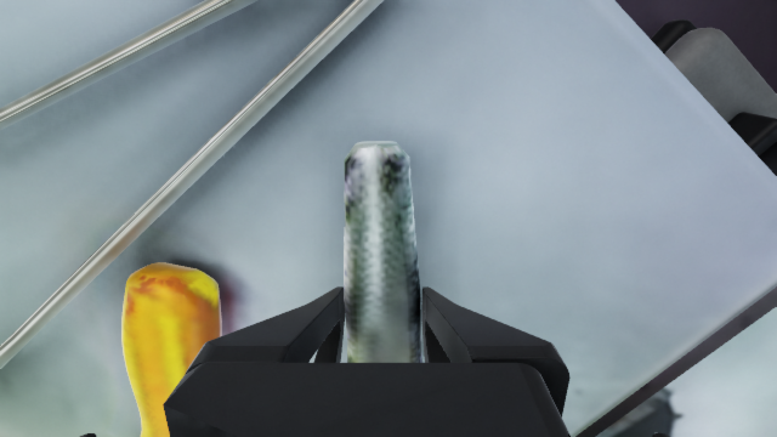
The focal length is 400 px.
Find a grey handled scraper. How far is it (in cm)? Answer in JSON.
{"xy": [397, 333], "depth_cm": 15.7}
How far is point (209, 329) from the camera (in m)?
0.175
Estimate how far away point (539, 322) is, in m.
0.196
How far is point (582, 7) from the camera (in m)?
0.140
